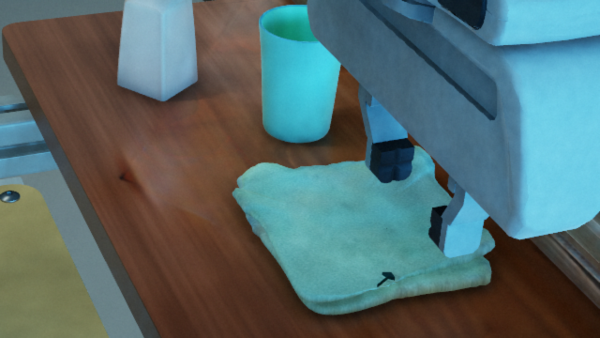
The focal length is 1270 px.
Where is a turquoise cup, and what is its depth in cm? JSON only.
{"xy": [307, 69], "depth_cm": 68.7}
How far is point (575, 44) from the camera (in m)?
0.46
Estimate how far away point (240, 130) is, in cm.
72.4
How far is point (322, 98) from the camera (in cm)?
70.2
